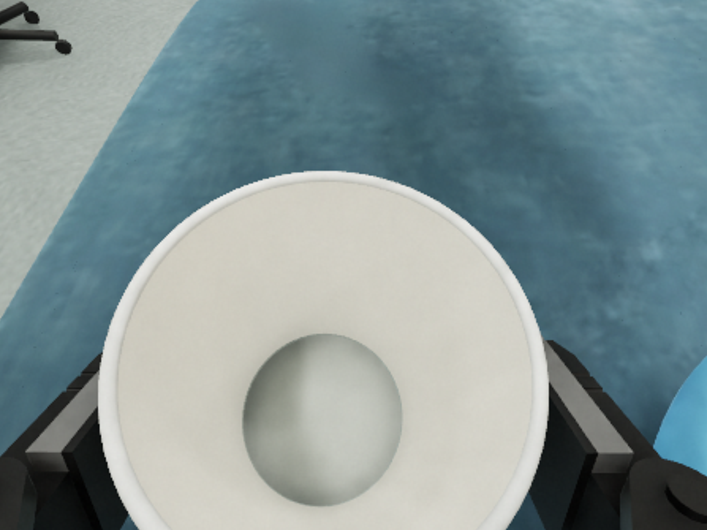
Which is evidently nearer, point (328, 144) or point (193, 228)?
point (193, 228)

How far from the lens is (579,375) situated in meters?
0.075

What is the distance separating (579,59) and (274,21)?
215 millimetres

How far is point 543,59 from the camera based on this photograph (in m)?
0.243

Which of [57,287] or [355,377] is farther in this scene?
[57,287]

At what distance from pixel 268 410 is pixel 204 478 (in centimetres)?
5.4

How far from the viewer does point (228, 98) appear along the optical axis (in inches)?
8.92

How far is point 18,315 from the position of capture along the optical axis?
0.516ft

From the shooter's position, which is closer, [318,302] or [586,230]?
[318,302]

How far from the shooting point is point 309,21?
10.66 inches

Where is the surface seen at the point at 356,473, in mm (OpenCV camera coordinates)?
(1, 64, 122)

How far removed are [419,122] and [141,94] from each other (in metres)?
0.174

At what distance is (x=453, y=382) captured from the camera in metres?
0.094

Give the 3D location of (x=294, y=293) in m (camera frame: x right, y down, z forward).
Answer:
(-0.018, 0.008, 0.115)

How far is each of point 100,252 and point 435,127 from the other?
183 mm

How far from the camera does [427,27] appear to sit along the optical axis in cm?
26.4

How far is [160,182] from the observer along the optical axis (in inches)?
7.59

